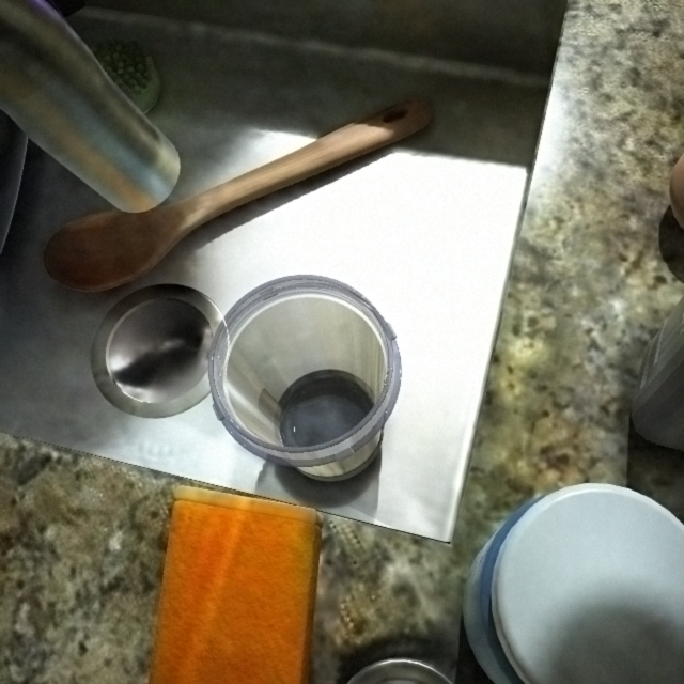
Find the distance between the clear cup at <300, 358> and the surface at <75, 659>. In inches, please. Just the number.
8.8
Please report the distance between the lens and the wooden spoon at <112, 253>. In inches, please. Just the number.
24.6
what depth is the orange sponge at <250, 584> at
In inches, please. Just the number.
14.6
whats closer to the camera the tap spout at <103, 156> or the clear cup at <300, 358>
tap spout
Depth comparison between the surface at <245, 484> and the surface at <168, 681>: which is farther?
surface at <245, 484>
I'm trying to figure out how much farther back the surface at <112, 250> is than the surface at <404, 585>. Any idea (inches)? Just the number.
9.4
